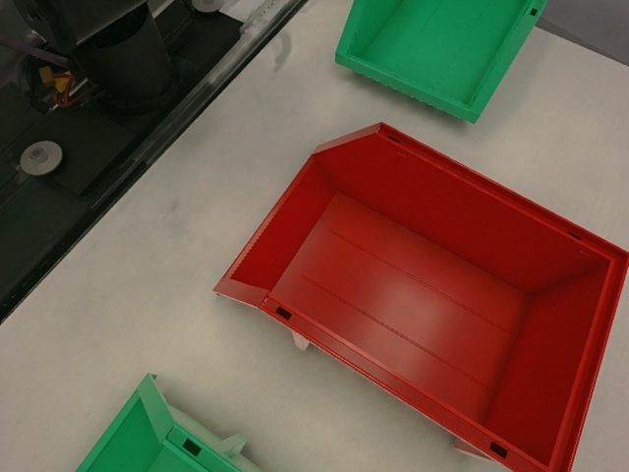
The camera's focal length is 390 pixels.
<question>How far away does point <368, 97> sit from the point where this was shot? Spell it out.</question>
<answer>Three hundred twenty-three millimetres.</answer>
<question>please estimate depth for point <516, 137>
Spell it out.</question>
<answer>Three hundred twelve millimetres.</answer>
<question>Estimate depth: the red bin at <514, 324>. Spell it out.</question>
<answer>Two hundred fifty-three millimetres.</answer>
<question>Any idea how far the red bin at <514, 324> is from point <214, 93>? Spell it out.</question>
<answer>Two hundred eighty-seven millimetres.</answer>
